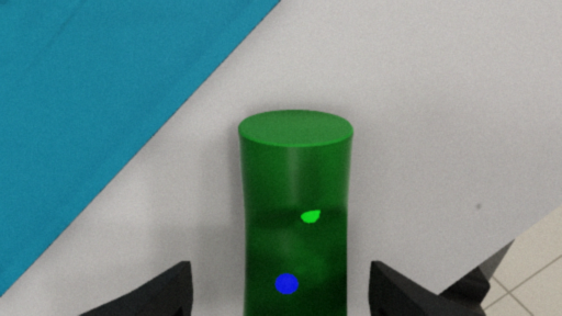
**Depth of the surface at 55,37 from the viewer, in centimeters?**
Maybe 13.8 cm.

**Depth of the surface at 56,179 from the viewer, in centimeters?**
Maybe 15.6 cm.

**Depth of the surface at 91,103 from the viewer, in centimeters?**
Maybe 14.6 cm.

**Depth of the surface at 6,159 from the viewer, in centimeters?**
Maybe 15.4 cm.

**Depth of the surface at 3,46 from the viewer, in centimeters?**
Maybe 14.0 cm.

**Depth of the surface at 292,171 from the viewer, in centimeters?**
Maybe 11.9 cm.

